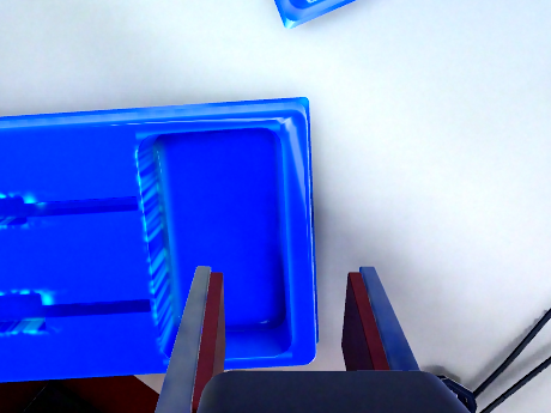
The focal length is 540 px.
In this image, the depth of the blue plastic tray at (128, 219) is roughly 185 mm.
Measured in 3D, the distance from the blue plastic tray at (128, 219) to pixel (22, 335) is 61 mm.
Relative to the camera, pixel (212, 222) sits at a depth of 208 mm.
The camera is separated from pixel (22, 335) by 195 mm.
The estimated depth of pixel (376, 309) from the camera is 115 mm.
